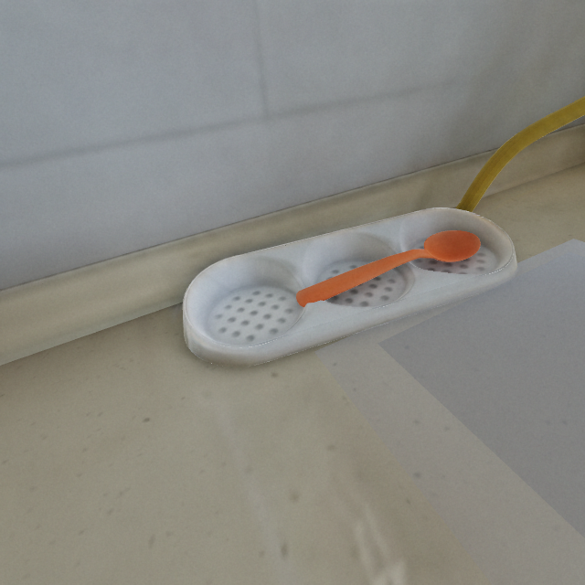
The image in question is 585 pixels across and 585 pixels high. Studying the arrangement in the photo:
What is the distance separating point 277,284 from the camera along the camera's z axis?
0.898 ft

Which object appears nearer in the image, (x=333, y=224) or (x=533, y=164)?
(x=333, y=224)

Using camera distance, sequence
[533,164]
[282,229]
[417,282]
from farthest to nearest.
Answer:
[533,164]
[282,229]
[417,282]

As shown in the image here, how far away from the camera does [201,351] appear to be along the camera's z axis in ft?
0.708

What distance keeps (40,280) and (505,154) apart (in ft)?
1.306

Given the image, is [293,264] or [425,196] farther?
[425,196]

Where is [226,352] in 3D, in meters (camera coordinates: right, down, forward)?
(-0.043, 0.039, 0.208)

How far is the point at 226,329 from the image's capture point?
0.237 m

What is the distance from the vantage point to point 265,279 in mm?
276

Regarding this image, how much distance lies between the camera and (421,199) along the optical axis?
1.160 feet

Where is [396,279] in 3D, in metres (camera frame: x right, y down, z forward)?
(0.086, -0.011, 0.266)

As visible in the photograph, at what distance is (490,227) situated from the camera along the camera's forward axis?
28.9 cm

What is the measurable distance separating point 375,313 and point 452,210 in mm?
154

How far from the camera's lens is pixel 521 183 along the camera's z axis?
41.4cm

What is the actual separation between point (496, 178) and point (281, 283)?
12.43 inches

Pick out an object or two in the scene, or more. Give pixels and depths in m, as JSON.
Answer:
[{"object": "yellow hose", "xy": [487, 175], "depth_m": 0.307}, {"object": "orange spoon", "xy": [449, 247], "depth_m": 0.288}]

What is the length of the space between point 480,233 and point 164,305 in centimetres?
29.1

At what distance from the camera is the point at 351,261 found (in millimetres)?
296
